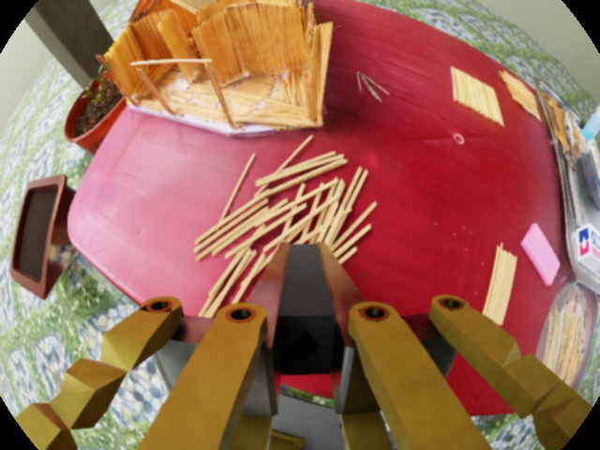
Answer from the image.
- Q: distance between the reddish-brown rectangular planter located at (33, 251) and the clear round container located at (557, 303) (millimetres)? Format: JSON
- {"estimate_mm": 1156}
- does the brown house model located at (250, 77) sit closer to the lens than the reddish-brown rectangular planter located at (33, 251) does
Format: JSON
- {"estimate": true}
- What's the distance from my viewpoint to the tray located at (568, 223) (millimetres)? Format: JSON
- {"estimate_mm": 120}
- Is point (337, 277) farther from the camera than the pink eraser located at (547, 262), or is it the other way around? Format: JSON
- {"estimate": "pink eraser located at (547, 262)"}
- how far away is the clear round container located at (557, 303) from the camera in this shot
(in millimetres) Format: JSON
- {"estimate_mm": 114}
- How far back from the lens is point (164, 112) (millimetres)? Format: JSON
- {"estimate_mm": 165}
